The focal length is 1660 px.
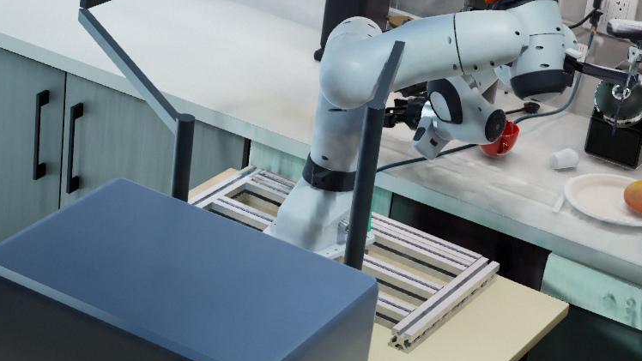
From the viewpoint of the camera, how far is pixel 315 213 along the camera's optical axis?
298.7 centimetres

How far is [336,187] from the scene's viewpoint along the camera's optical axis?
3.00m

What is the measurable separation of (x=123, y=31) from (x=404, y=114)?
0.85 meters

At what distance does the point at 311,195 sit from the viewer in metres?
3.01

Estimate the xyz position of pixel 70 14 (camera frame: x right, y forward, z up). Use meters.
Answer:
(-0.609, 4.040, 0.405)

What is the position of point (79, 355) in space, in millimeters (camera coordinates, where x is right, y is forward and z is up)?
(-362, 2484, -262)

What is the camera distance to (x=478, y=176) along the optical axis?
350.3cm

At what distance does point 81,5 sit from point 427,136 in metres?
0.75

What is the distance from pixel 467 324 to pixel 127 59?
0.79 meters

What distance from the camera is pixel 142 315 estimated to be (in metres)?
2.46

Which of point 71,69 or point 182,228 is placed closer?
point 182,228

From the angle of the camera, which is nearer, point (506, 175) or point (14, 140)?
point (506, 175)

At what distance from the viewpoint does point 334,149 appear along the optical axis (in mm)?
2983

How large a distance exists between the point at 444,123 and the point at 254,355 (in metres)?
1.12

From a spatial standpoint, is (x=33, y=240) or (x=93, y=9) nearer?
(x=33, y=240)

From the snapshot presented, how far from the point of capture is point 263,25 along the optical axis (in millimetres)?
4120

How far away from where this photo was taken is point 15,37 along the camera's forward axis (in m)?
3.88

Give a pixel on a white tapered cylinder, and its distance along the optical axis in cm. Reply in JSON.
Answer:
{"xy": [556, 159], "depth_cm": 355.6}
